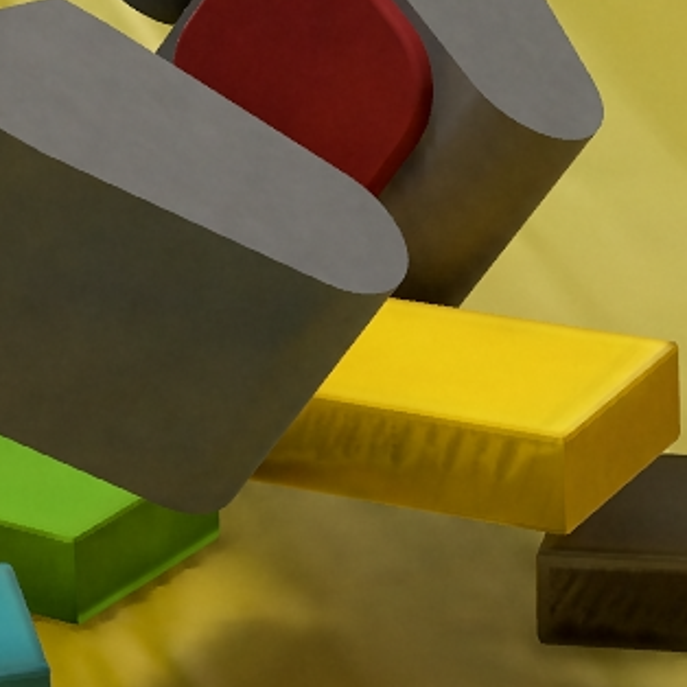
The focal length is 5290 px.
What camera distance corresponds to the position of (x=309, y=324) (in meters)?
0.525

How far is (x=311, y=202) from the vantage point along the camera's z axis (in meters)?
0.530

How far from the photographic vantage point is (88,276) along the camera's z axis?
521 millimetres

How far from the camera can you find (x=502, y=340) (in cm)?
56.1

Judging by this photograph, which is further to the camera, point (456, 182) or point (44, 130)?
point (456, 182)

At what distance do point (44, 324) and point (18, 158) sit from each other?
21 mm

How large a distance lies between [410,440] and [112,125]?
5.0 centimetres

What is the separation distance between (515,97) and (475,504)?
0.048 meters

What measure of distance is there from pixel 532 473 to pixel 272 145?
4.3cm

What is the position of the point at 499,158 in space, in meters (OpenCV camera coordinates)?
(0.017, -0.020, 0.564)

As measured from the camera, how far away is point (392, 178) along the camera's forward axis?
0.571 metres

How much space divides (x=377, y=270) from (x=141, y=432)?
30 millimetres

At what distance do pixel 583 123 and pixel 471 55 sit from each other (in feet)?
0.047

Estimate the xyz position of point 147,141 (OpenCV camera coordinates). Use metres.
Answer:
(-0.019, -0.020, 0.522)

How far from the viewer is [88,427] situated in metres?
0.534

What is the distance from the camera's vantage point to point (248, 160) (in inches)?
20.83

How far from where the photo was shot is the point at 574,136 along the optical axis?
22.24 inches

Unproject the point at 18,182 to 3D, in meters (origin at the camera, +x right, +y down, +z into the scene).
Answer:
(-0.032, -0.016, 0.514)

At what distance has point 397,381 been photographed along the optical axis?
0.551 m

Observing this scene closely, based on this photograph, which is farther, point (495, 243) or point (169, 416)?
point (495, 243)
